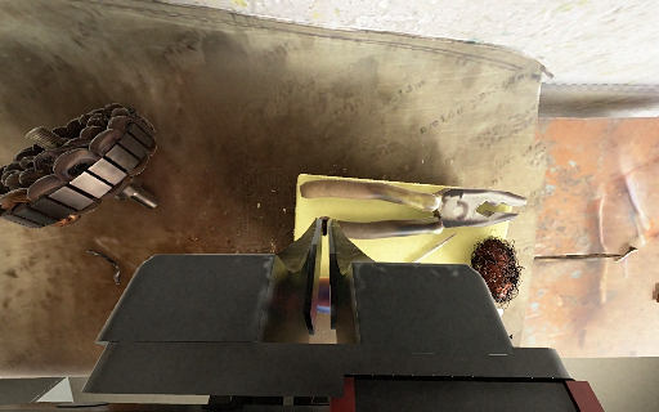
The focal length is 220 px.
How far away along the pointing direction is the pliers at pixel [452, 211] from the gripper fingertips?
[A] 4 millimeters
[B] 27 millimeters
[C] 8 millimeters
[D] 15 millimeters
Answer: B
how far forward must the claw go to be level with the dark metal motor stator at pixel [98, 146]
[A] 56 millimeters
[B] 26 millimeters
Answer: A
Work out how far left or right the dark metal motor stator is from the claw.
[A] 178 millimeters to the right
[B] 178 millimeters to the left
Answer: B
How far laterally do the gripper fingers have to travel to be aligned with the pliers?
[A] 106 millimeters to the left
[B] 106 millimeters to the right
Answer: B
